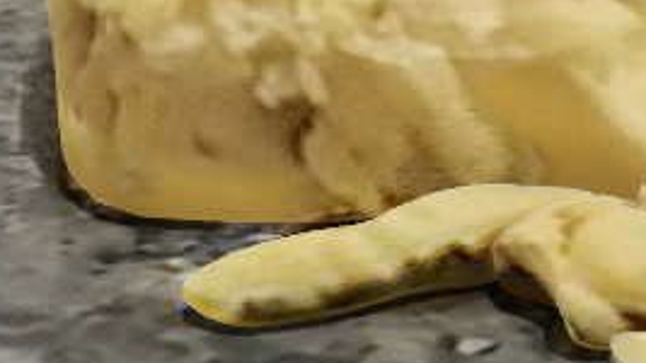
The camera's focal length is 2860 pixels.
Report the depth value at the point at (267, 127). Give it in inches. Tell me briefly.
The point at (267, 127) lies at roughly 17.6 in from the camera.
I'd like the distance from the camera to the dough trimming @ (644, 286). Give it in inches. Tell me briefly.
Looking through the camera, the dough trimming @ (644, 286) is about 16.4 in away.
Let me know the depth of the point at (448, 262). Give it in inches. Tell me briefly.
Along the camera's viewing axis, the point at (448, 262) is 17.0 in out.
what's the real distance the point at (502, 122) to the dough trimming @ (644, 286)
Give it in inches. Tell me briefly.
Straight-line distance, the point at (502, 122) to the dough trimming @ (644, 286): 1.8 in.
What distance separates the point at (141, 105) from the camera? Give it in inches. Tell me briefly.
In camera coordinates, the point at (141, 105) has a depth of 17.7 in.
